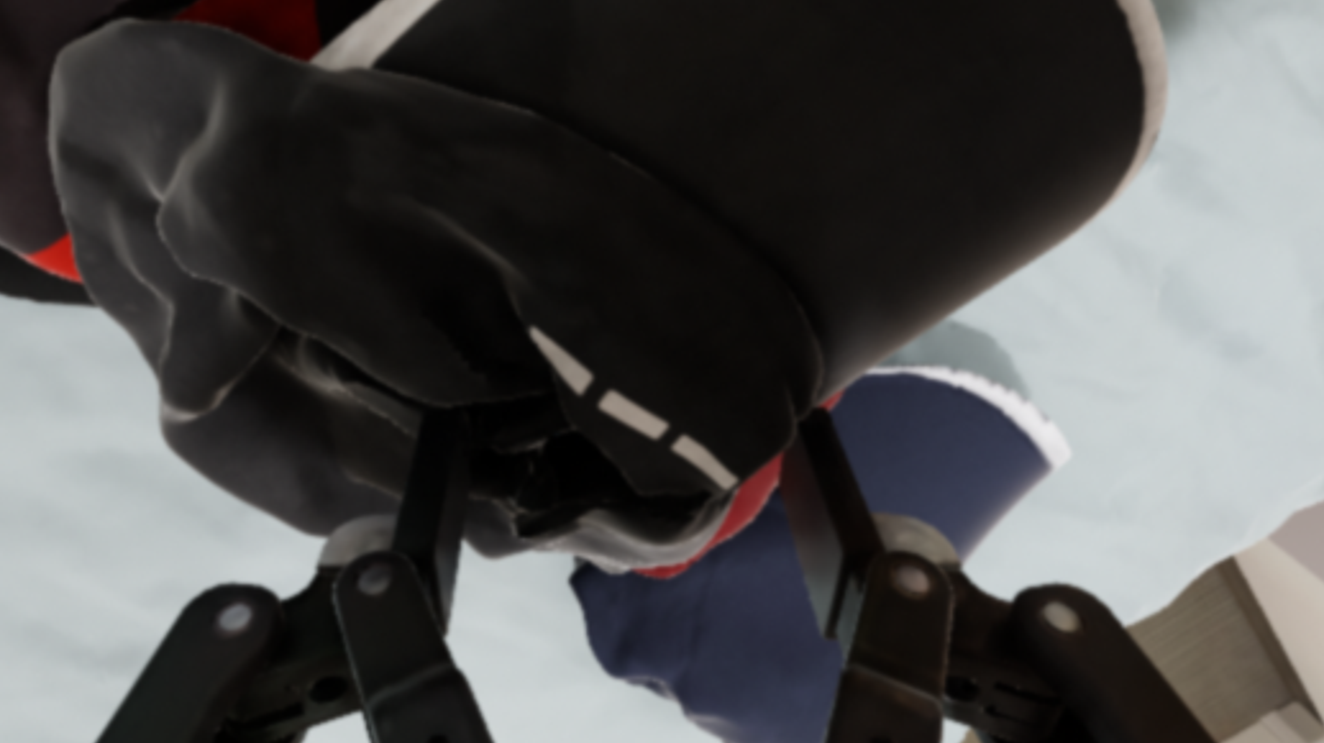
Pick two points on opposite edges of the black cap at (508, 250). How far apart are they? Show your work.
True span ≈ 20.3 cm
Edge pixels: (156, 380), (1154, 14)
Span in the image = √((1154 - 156)² + (380 - 14)²) = 1063 px
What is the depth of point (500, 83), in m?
0.127
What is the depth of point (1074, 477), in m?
0.393
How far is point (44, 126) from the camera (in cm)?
18.4
